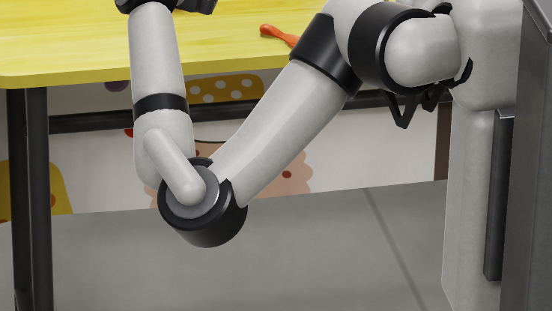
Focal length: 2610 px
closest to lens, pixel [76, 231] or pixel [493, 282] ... pixel [493, 282]
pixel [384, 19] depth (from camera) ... 2.82 meters
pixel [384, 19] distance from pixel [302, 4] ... 0.87 meters
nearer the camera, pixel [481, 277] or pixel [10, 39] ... pixel [481, 277]
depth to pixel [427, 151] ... 4.23 meters
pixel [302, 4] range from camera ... 3.68 meters
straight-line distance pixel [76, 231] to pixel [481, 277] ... 1.65 meters
